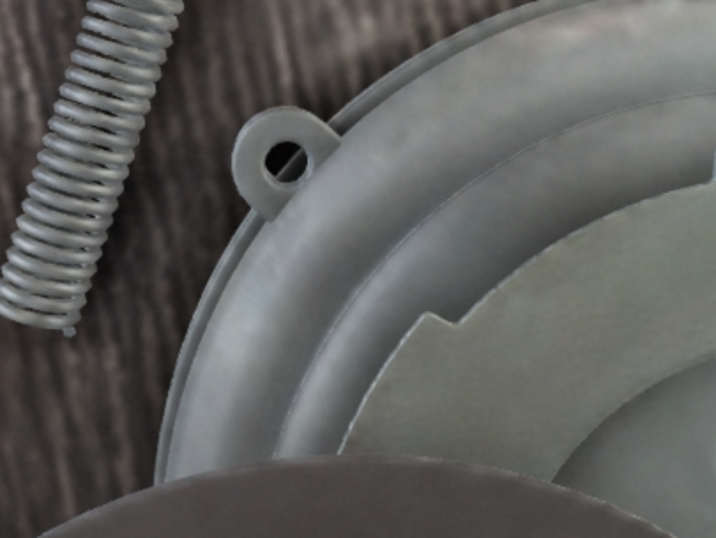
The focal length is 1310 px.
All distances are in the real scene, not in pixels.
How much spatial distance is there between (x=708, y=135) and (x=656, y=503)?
0.042m

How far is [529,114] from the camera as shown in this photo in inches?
6.33

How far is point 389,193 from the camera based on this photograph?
0.161 meters

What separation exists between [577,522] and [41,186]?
0.098 metres

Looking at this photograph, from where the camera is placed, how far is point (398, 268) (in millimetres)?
152

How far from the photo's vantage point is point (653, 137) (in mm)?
151

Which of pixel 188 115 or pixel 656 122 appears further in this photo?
pixel 188 115

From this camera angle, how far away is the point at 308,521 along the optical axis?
0.101m

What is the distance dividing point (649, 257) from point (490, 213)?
0.060 feet

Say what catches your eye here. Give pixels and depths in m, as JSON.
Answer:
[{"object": "notched grey metal disc", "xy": [598, 298], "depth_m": 0.145}]

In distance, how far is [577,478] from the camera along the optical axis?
0.491 feet

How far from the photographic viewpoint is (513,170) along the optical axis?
0.152 meters

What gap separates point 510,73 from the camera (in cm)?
16.2

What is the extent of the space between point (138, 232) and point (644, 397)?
7.2 cm

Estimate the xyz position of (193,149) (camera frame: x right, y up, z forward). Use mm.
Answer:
(-23, 17, 180)

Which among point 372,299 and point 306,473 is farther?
point 372,299

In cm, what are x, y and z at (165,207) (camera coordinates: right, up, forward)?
(-2.7, 0.8, 18.1)

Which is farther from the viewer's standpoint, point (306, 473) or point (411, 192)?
point (411, 192)
